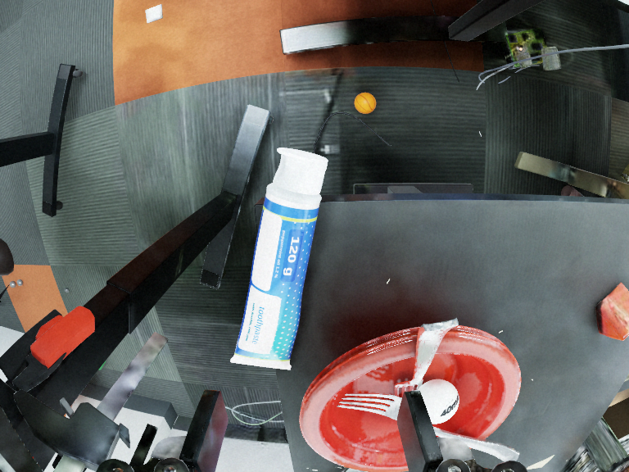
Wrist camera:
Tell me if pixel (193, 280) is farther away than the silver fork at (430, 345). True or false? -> True
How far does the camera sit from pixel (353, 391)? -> The depth is 0.254 m.
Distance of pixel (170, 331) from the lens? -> Around 1.181 m.
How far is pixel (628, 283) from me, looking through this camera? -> The camera is 0.217 m from pixel (628, 283).
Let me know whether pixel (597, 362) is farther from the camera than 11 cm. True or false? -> True
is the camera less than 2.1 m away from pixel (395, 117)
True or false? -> True
